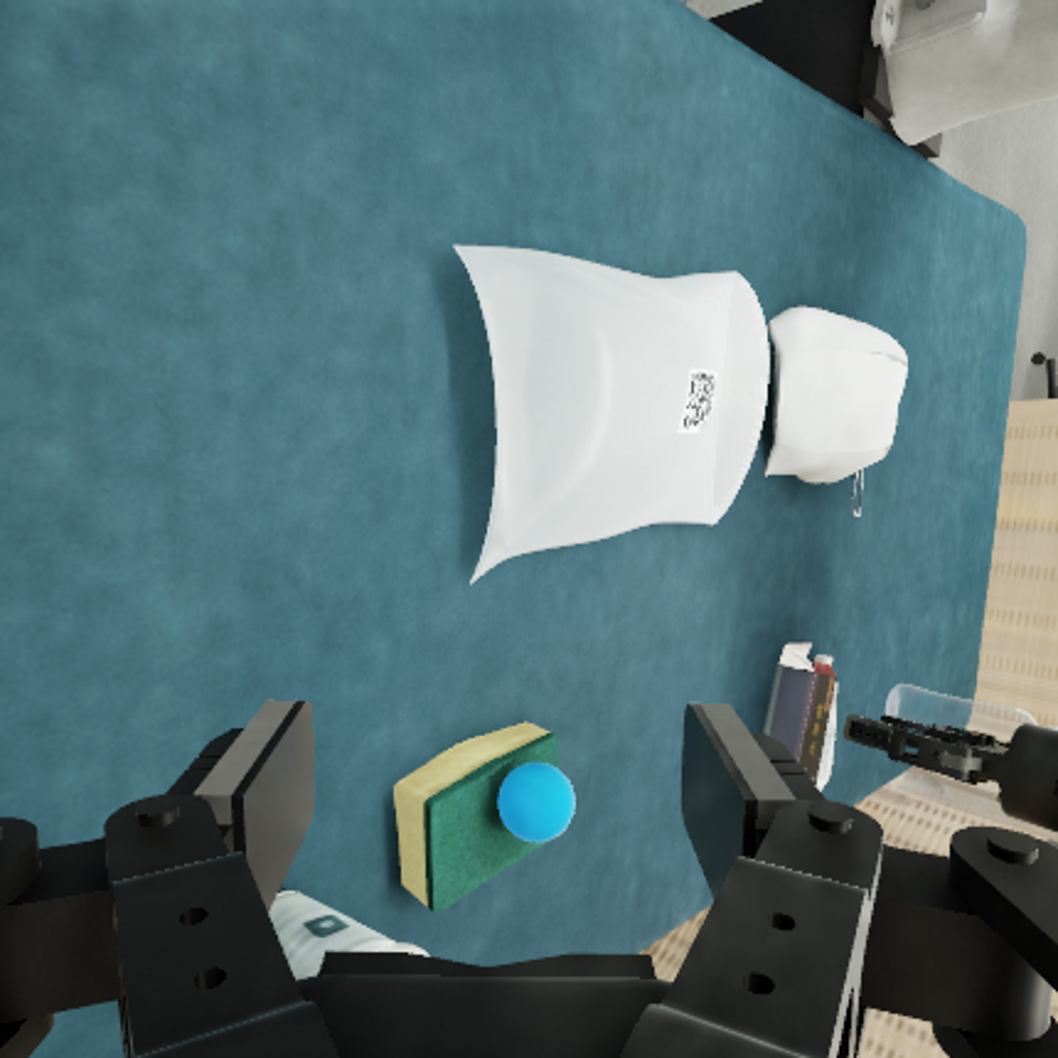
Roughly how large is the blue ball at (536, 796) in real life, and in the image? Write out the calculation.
Real span: about 4.3 cm
Edges: (536, 762), (536, 840)
Span in the image = 840 - 762 = 78 px
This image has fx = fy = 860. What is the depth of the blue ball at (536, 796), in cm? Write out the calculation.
Distance = focal length * real span / span in the image = 860 * 4.3 / 78 = 47.4 cm
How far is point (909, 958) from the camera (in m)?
0.097
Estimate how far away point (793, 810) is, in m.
0.106
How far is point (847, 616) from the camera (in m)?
0.912
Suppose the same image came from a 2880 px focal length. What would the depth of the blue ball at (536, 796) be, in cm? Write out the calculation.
Distance = focal length * real span / span in the image = 2880 * 4.3 / 78 = 158.8 cm
